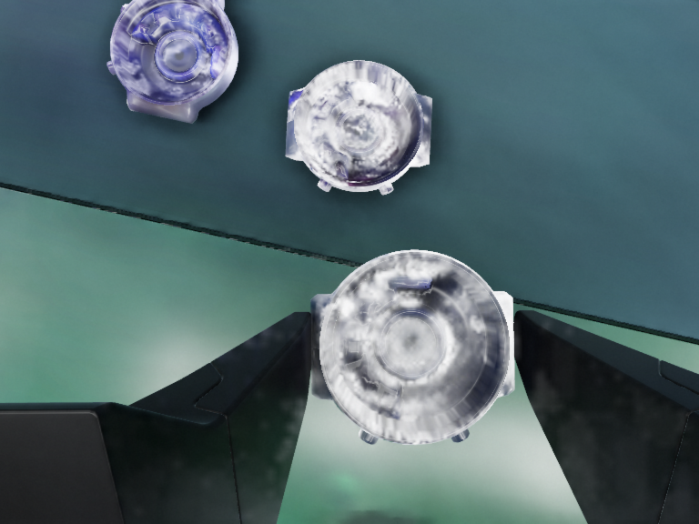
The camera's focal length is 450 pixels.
Checking: how far is the spot at pixel x=355, y=389 from my camera right now in inches? -> 4.2 inches
the depth at the spot at pixel x=309, y=361 in inches? -> 4.1 inches
Find the depth of the spot at pixel x=31, y=316. Give it in inches. -> 6.5 inches
Does the spot at pixel x=27, y=127 appear closer to the camera than the spot at pixel x=478, y=278 in this picture? -> No
What's the depth to the spot at pixel x=29, y=135 in inches? -> 6.8 inches
how far away is the spot at pixel x=80, y=305 from the camera in this shot
Give it in inches. -> 6.5 inches
